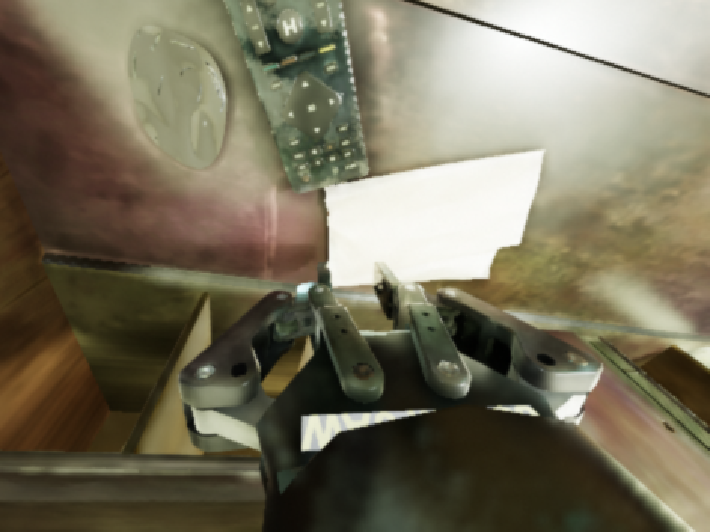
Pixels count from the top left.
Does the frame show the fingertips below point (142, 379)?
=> no
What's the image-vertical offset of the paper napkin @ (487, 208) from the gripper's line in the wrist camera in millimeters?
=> up: 37 mm
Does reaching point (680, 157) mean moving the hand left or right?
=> right
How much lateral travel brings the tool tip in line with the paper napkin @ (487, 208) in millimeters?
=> right: 123 mm
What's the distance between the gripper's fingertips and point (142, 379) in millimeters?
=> 315 mm
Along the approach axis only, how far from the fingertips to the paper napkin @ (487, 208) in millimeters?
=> 44 mm
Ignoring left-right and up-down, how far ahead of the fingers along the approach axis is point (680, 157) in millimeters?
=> 38 mm
